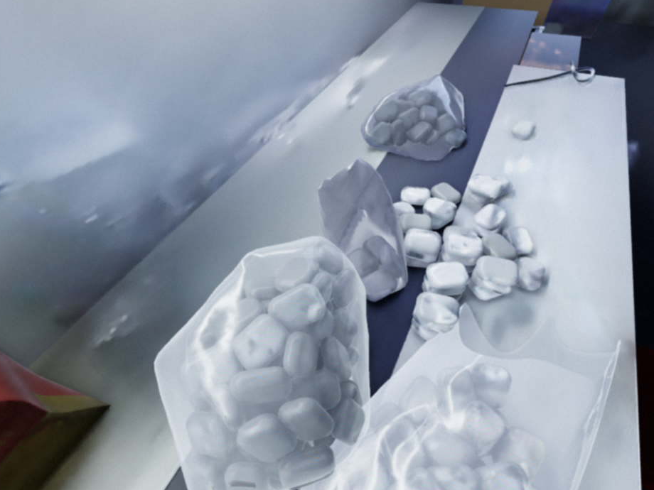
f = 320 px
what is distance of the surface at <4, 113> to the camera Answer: 40.4cm
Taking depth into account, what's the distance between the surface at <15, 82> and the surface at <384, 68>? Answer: 101.5cm
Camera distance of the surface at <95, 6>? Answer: 45.3cm
